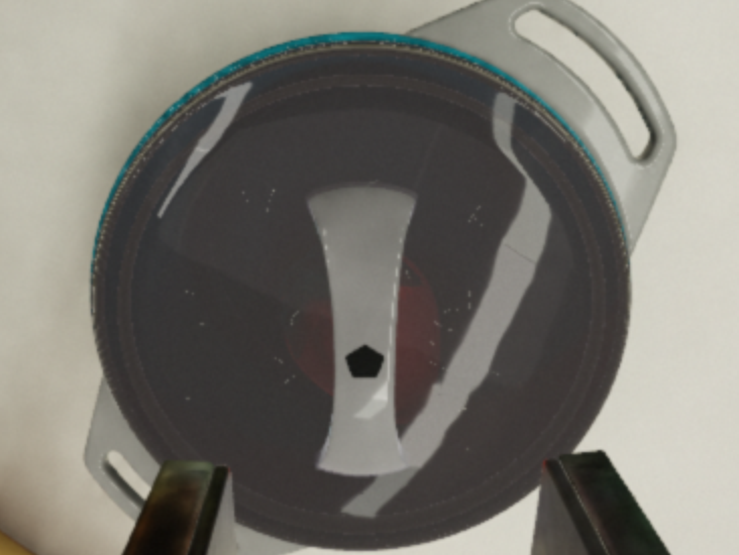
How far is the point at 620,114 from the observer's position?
0.678 ft

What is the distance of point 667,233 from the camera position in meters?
0.219

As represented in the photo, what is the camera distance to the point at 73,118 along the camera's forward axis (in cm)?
20.2

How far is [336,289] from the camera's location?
0.120 meters

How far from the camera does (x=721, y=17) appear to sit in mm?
198

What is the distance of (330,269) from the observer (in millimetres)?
120

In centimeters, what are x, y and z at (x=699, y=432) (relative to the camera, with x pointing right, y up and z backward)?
(12.4, -6.1, -24.2)

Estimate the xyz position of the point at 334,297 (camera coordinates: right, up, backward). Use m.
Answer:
(-0.006, -0.003, -0.120)

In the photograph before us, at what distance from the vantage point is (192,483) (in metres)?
0.065

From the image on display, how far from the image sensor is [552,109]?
0.128 m
